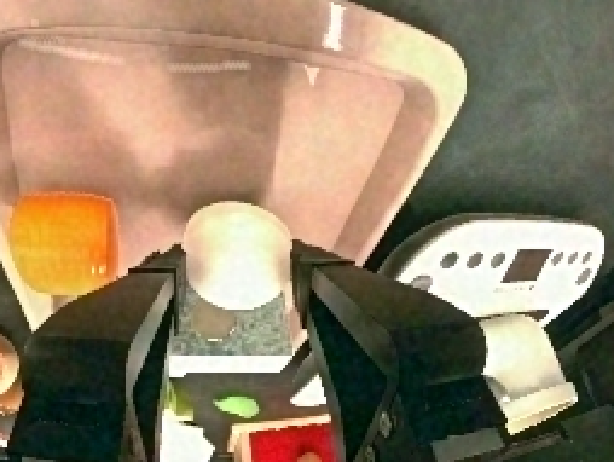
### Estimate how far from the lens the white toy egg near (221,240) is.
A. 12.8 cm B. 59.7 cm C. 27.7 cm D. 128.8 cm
A

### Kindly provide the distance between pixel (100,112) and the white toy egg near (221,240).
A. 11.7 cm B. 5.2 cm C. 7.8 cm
B

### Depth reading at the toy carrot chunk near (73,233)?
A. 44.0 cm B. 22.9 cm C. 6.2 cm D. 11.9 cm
D

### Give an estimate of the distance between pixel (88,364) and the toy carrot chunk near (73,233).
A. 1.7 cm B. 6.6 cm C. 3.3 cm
B

